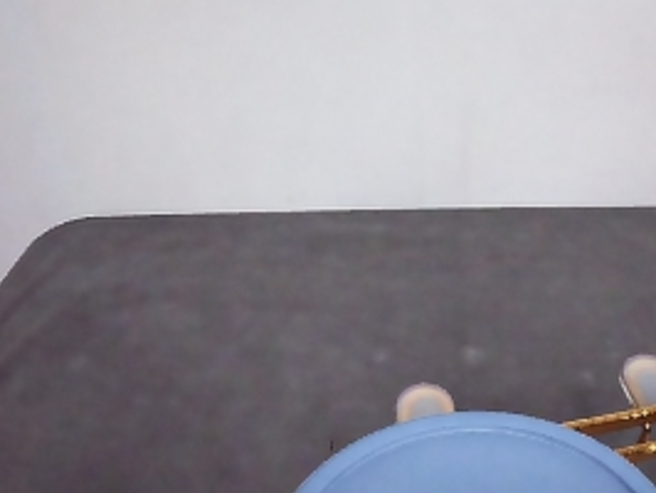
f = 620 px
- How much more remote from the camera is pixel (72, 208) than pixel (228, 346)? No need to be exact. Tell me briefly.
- Around 7 in deeper.
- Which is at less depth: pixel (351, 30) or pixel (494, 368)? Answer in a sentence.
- It's pixel (494, 368).
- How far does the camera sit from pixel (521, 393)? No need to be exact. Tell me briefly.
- About 15 in from the camera.
